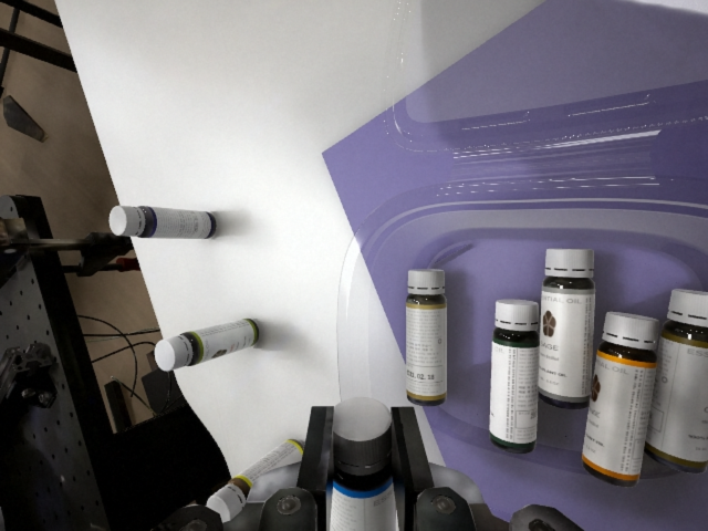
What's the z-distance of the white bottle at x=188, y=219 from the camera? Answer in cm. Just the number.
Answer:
30.9
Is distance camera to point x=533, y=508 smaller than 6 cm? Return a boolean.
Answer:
False
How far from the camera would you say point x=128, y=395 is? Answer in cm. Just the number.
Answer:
165.6
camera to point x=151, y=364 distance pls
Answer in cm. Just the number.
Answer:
150.9
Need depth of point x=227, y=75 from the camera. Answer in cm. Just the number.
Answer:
32.2
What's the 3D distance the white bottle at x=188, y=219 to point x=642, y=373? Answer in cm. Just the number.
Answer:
30.3
